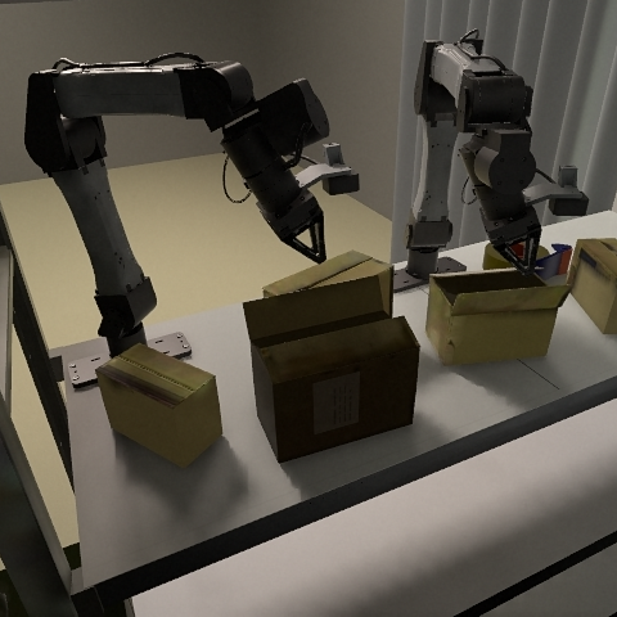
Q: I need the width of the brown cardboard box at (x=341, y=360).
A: 22.9cm.
